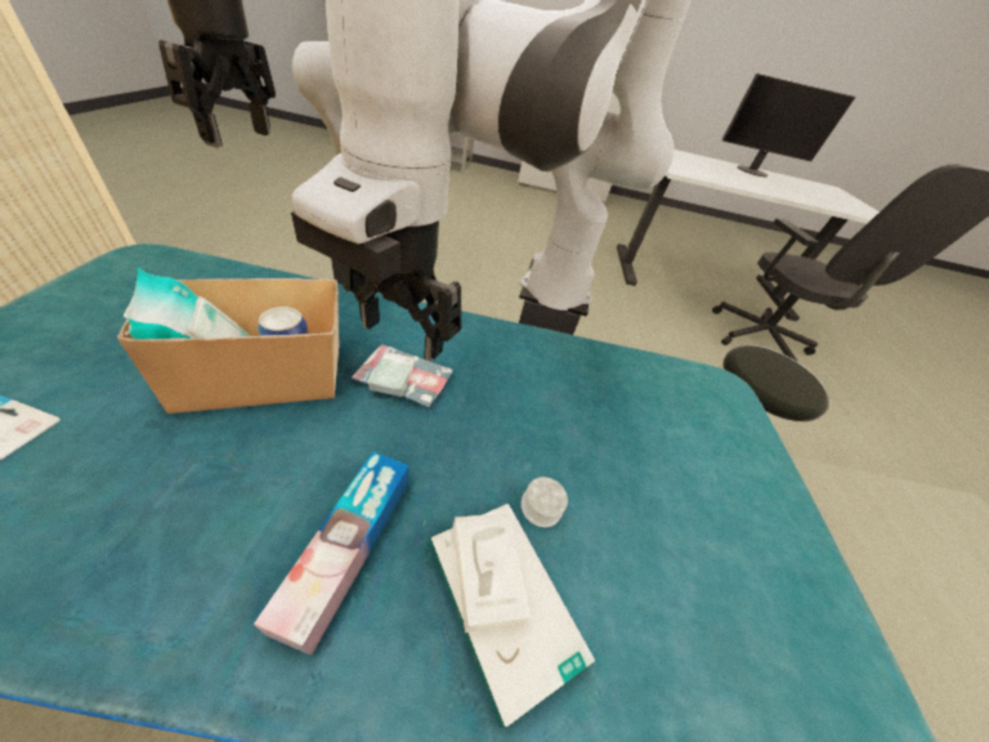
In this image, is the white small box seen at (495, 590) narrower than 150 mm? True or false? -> True
